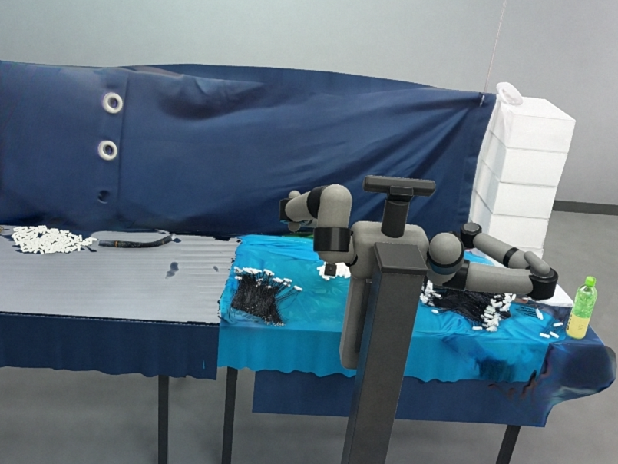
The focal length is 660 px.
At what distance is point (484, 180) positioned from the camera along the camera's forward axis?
2613 mm

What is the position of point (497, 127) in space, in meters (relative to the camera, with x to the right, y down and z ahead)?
(0.720, -0.400, 2.507)

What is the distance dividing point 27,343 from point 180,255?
618mm

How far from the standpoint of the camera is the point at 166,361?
2126 millimetres

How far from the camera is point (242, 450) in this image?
2.620 meters

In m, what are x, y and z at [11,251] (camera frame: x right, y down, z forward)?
(-1.068, 0.070, 2.358)

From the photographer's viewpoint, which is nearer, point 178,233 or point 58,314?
point 58,314

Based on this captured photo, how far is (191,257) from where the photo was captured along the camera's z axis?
8.008 feet

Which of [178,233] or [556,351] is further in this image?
[178,233]

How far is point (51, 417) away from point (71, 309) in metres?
0.842

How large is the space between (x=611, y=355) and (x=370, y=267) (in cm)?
106.6

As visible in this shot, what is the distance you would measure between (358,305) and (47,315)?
3.270ft

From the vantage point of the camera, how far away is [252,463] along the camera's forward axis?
256.4cm

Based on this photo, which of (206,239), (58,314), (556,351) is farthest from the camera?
(206,239)

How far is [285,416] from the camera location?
282.0cm

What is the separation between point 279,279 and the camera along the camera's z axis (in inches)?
92.90

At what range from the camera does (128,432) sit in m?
2.642

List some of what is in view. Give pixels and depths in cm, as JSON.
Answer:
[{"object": "white box", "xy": [534, 131], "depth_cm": 236.1}, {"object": "black cable", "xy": [130, 245], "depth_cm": 245.8}, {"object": "green plastic bottle", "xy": [583, 292], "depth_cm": 216.7}]
